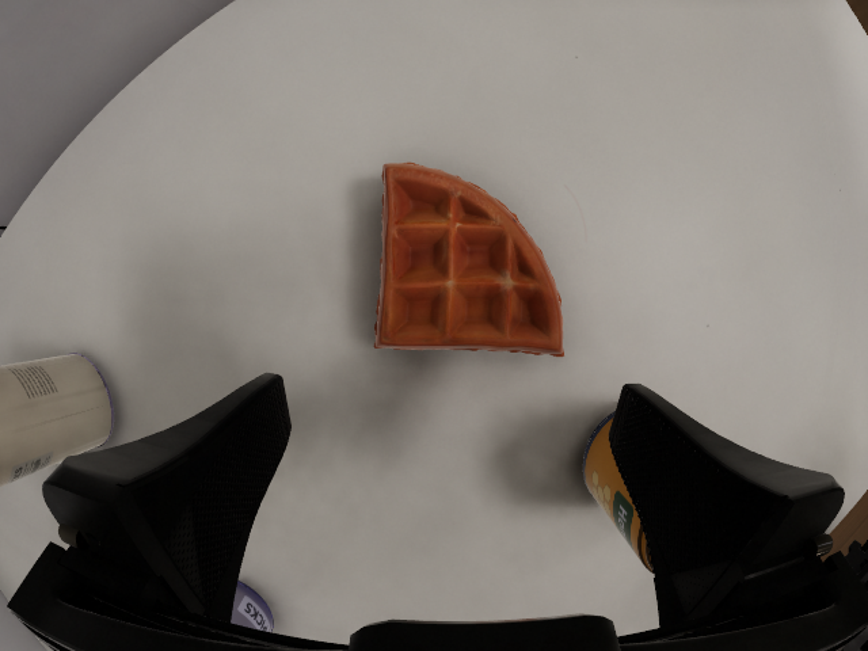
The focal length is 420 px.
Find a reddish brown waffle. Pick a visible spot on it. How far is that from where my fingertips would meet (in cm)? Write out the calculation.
Where the fingertips would meet: pixel (453, 406), depth: about 12.0 cm
Reddish brown waffle: pixel (495, 300), depth: about 17.8 cm
Forward = object depth - fingertip depth = 17.8 - 12.0 = 5.8 cm
Right of the fingertips: about 2.1 cm
Down from the fingertips: about -3.4 cm
Total distance = sqrt(forward^2 + right^2 + down^2) = sqrt(5.8^2 + 2.1^2 + (-3.4)^2) = 7.0 cm
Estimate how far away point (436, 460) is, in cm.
21.6
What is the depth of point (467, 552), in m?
0.222
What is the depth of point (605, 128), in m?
0.200
